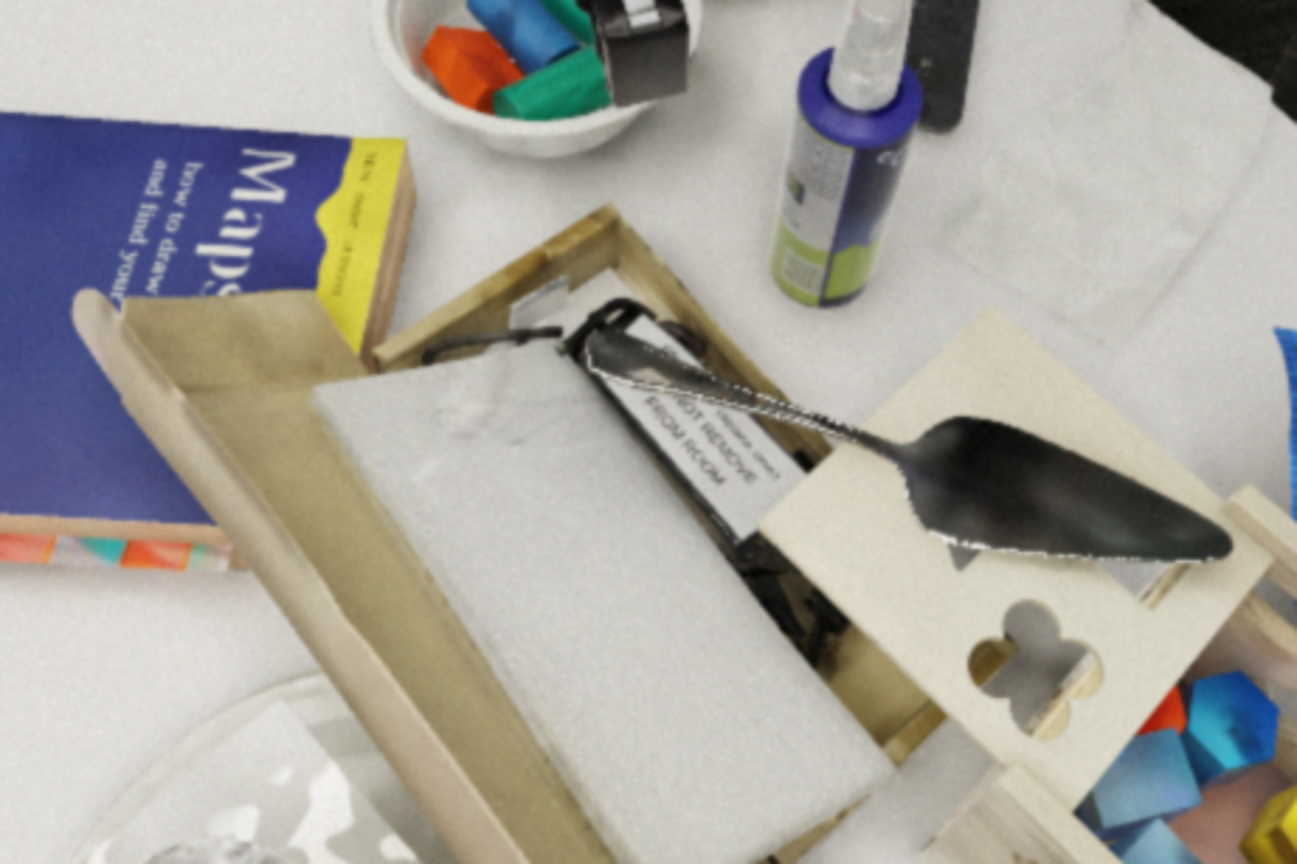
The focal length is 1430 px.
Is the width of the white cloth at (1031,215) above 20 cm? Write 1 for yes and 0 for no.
0
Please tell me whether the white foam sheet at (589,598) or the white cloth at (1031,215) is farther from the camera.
The white cloth.
